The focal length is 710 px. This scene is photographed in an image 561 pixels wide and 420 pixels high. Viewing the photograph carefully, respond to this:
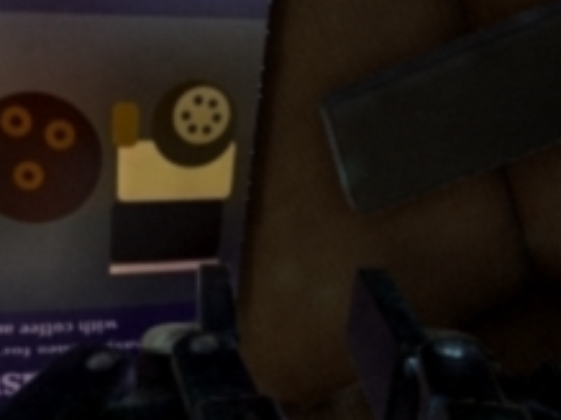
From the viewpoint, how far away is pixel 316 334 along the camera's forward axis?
0.923 feet

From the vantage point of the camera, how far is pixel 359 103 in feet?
0.761

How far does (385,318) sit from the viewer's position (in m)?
0.148

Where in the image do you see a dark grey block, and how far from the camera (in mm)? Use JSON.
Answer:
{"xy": [439, 121], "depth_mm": 240}

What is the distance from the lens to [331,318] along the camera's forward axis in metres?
0.280

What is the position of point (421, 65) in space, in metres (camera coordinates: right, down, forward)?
(0.042, -0.044, 0.236)

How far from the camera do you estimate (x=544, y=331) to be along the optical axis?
0.875ft

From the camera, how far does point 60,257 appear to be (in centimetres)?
22.7

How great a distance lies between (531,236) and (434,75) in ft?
0.306

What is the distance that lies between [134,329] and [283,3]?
11.9 centimetres

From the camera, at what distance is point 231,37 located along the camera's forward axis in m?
0.220

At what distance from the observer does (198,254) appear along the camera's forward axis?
245 mm

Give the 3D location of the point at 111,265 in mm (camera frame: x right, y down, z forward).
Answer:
(-58, 19, 235)
